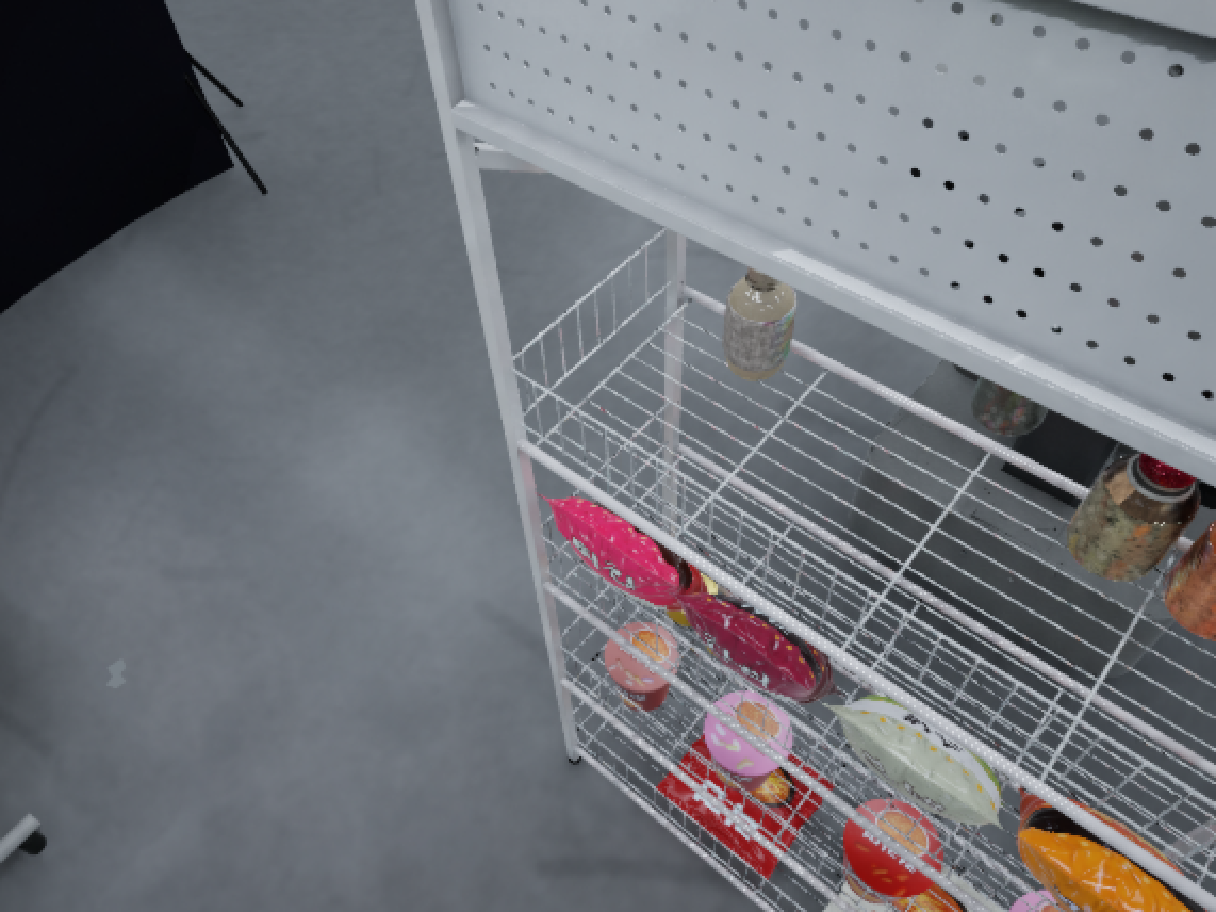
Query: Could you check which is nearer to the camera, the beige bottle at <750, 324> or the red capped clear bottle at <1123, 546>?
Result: The red capped clear bottle
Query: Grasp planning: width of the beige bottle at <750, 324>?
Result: Approx. 6.2 centimeters
